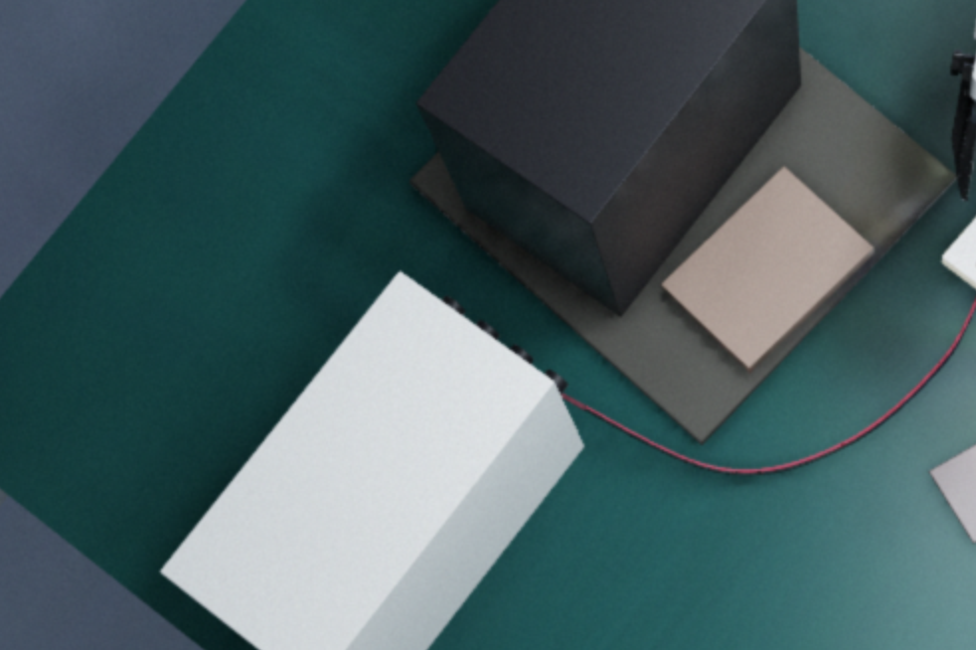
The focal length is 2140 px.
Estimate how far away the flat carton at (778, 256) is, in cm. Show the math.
True size: about 12.6 cm
Opposite edges: (704, 329), (829, 208)
Size in the image = sqrt((829 - 704)^2 + (329 - 208)^2) = 174 px
Depth = focal length * true size / size in the image = 2140 * 12.6 / 174 = 155.0 cm
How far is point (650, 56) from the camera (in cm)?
138.3
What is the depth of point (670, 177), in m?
1.442
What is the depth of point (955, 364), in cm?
151.9
